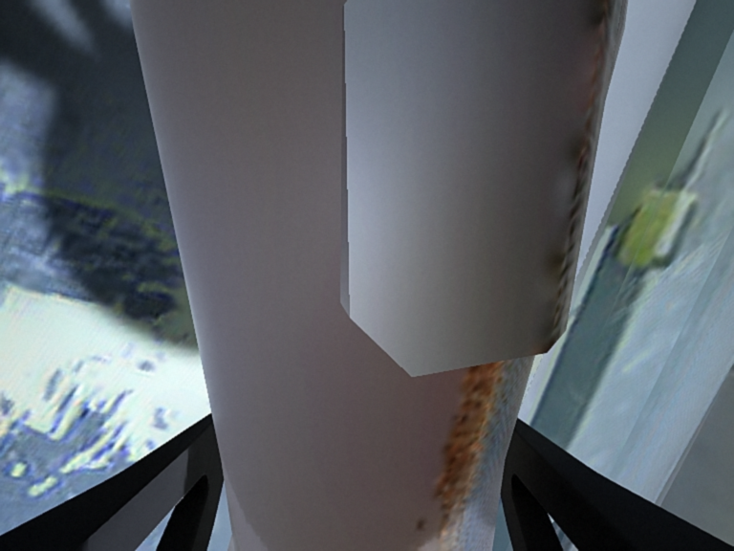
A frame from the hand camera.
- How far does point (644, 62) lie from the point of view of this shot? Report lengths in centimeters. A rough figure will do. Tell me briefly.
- Point (644, 62) sits 18 cm from the camera.
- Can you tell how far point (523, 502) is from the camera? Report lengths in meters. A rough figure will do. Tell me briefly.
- The range from the camera to point (523, 502) is 0.10 m.
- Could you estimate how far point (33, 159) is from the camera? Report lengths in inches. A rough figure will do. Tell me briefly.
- The distance between the lens and point (33, 159) is 5 in.
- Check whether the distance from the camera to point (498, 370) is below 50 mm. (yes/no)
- No.
